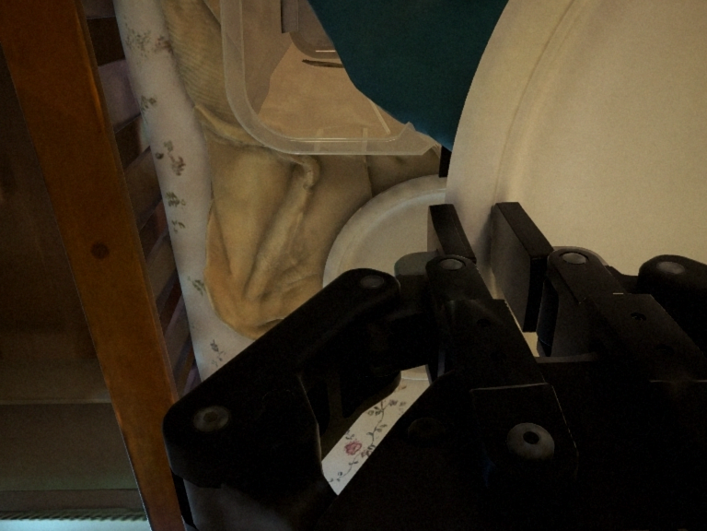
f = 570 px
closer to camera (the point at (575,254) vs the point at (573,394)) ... The point at (573,394).
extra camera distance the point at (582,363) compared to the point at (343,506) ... 0.9 inches.
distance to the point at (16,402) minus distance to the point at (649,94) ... 49.5 inches.
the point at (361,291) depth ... 4.6 inches.
